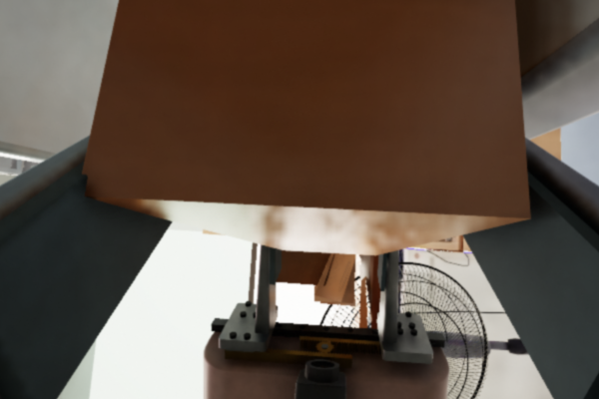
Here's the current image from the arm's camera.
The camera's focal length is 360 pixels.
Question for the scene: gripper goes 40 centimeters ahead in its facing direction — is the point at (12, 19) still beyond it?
nope
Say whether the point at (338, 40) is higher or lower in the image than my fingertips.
higher
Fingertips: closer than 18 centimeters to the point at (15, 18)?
nope
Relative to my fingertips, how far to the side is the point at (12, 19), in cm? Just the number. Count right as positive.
-29.2
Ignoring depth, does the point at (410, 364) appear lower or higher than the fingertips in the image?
lower
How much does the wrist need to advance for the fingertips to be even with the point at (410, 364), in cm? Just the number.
6.8
